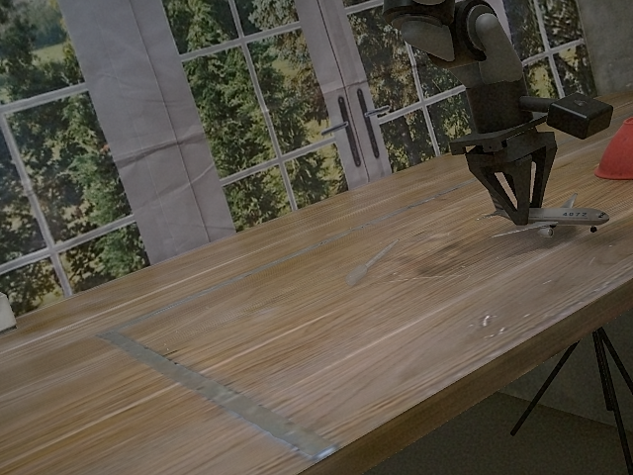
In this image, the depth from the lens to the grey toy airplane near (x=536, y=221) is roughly 756 mm.
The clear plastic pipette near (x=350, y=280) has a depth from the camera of 776 mm.
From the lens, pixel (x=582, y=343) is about 1999 mm away.
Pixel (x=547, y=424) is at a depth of 2100 mm.
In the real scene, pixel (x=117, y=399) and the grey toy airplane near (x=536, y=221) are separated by 430 mm, point to point.
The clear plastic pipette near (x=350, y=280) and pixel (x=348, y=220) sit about 337 mm from each other.
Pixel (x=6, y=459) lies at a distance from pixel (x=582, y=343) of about 1700 mm.
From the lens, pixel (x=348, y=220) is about 1106 mm away.
